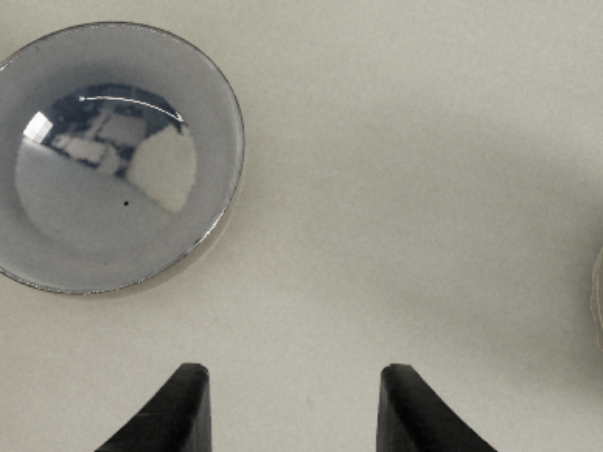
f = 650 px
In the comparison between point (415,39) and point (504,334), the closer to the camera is point (504,334).
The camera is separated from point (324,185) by 36.9 cm.
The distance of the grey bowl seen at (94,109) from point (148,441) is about 29.9 cm.
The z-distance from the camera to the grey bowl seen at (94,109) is 35.8 cm.
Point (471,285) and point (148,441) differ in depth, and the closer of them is point (148,441).
